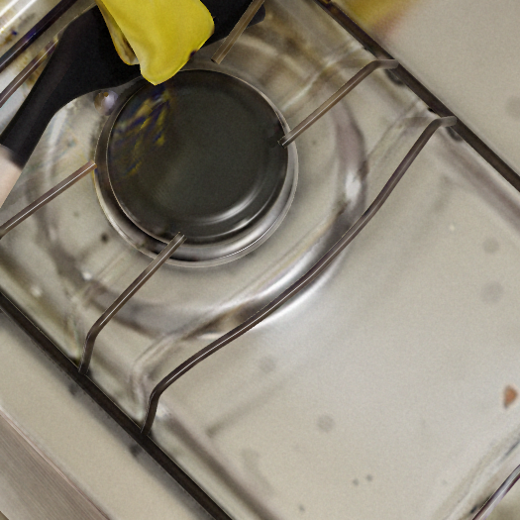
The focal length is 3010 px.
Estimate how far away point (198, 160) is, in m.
1.170
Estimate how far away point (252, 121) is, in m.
1.174
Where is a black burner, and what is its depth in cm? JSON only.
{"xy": [229, 158], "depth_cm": 117.0}
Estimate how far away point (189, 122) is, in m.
1.173
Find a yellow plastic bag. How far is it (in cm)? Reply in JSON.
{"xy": [143, 36], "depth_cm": 113.0}
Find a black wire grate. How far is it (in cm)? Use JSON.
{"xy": [5, 305], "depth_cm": 116.7}
